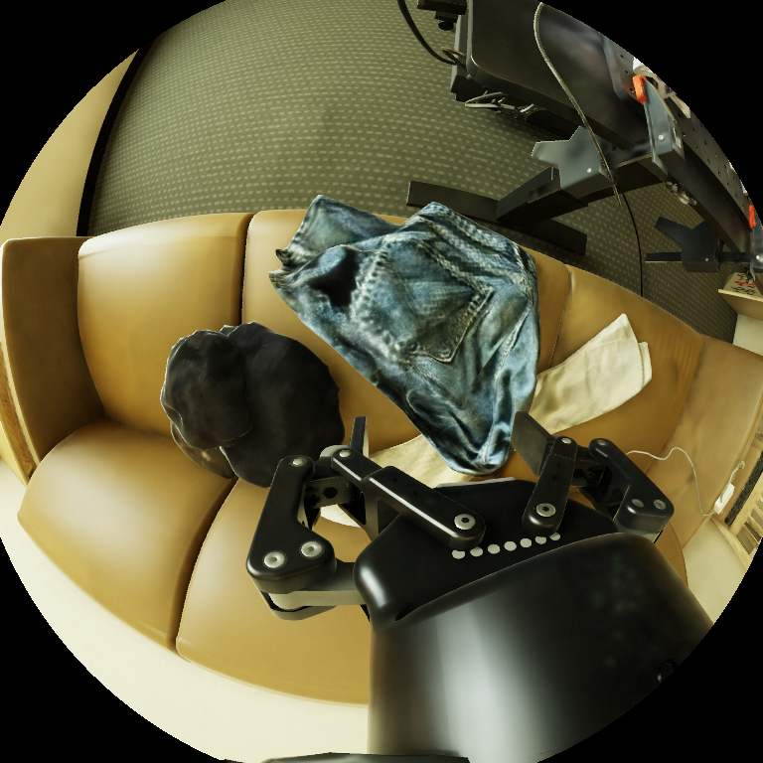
With 90 mm more along my pointing direction, would I still be short of the blue denim jeans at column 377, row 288?
Answer: Yep.
Up or down from the gripper's aim in the wrist cam: how far to the blue denim jeans? Answer in mm.
Answer: 80 up
Need to know: does aligning with the spot at column 349, row 350 require a leftward move of the jaws?
Answer: Yep.
Checking: how far is the spot at column 523, row 265 from my camera right now? Answer in mm. Number only.
Answer: 359
